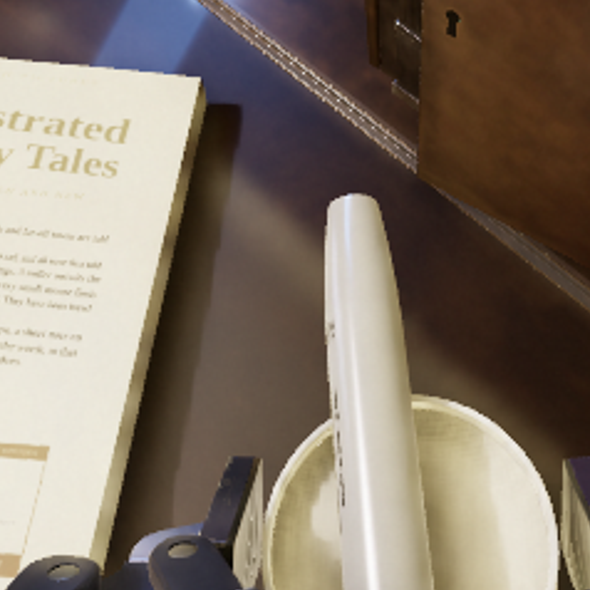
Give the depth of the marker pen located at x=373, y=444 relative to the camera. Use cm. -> 17.9cm.
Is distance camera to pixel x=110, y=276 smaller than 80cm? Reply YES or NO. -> YES.
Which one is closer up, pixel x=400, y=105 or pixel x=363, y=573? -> Pixel x=363, y=573.
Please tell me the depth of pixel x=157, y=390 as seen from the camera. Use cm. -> 34.2cm.
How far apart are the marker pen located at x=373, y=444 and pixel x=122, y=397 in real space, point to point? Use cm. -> 15.7cm.
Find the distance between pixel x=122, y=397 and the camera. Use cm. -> 31.9cm.
